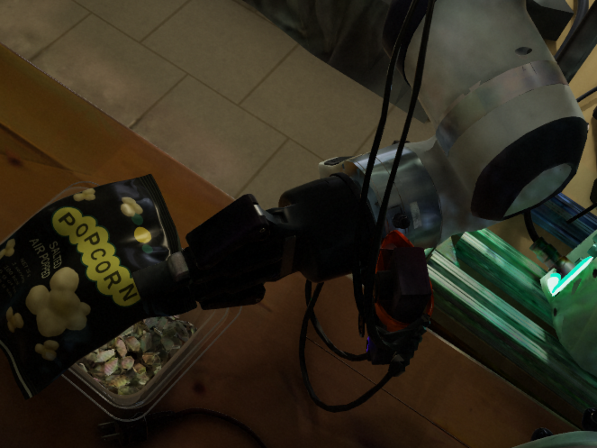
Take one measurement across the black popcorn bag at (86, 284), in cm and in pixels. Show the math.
True span ≈ 11.5 cm
Opposite edges: (45, 207), (115, 337)
Apparent span = √((115 - 45)² + (337 - 207)²) = 148 px
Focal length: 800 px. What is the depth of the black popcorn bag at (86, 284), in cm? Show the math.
Depth = focal length · true span / apparent span = 800 · 11.5 / 148 = 62.2 cm
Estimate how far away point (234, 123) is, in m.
2.03
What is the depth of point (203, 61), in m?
2.12
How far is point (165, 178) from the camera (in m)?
0.82
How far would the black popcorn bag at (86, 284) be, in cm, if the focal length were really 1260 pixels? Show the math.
Depth = focal length · true span / apparent span = 1260 · 11.5 / 148 = 97.9 cm
